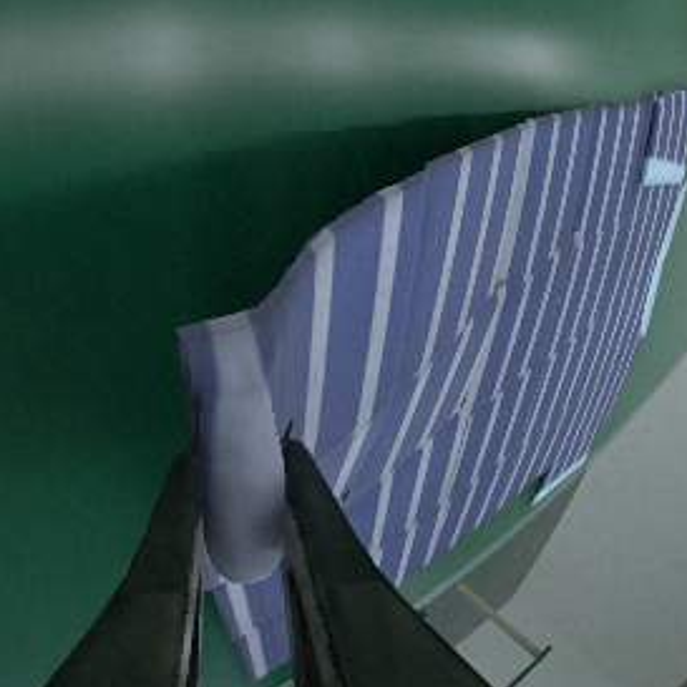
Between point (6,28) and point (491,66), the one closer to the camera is point (6,28).
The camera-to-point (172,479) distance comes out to four inches.
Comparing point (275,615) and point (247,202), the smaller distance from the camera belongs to point (247,202).
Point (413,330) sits seven inches from the camera.
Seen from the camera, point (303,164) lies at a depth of six inches.
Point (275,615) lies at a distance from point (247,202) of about nine inches.
